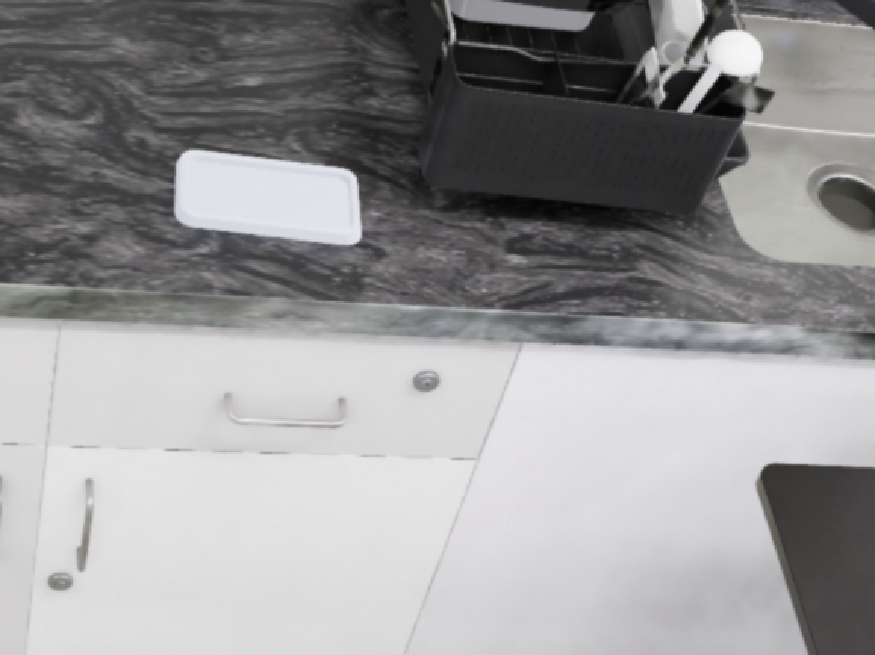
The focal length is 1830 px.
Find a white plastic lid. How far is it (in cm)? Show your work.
Pixel: (206, 198)
Edge pixels: (175, 186), (358, 208)
Span in the image = sqrt((358 - 175)^2 + (208 - 186)^2) = 184 px
Actual span ≈ 15.8 cm
Depth = focal length * actual span / span in the image = 1830 * 15.8 / 184 = 157.1 cm
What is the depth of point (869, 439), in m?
1.794
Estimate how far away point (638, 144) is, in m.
1.560
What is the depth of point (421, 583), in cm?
187.3
